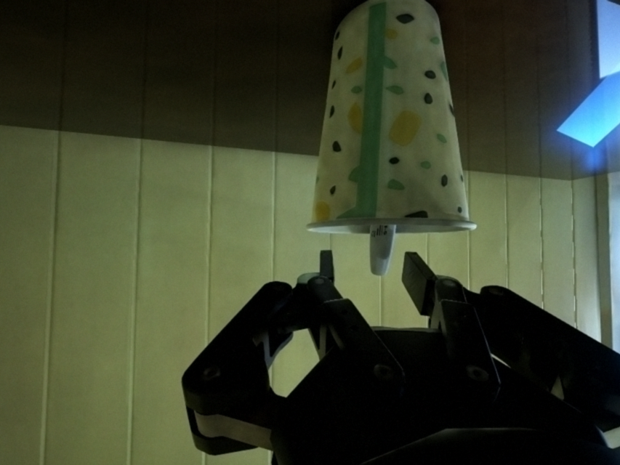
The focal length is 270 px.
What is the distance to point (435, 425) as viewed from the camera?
0.211 feet

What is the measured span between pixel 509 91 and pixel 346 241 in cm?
25.2

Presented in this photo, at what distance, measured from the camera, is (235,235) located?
0.360m

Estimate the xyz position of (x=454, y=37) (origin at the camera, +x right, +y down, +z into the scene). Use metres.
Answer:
(0.083, -0.112, 0.150)

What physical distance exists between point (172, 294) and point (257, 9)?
12.44 inches

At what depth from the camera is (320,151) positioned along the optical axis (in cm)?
14.4

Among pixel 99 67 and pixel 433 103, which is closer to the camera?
pixel 433 103

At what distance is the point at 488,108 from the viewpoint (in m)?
0.227

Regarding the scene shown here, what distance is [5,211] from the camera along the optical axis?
12.05 inches

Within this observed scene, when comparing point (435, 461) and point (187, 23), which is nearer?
point (435, 461)

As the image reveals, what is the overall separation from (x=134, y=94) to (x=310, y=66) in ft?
0.485

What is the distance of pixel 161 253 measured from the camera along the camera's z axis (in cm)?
34.0

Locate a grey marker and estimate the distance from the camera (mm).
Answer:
[379, 247], 176 mm

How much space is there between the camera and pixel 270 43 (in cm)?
16.0

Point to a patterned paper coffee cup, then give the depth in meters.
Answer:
[408, 175], 0.111 meters

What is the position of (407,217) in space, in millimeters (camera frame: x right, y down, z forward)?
(40, -6, 108)

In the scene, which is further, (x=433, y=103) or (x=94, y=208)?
(x=94, y=208)

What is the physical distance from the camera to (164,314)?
338 mm

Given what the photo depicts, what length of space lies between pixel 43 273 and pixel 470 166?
0.570 meters
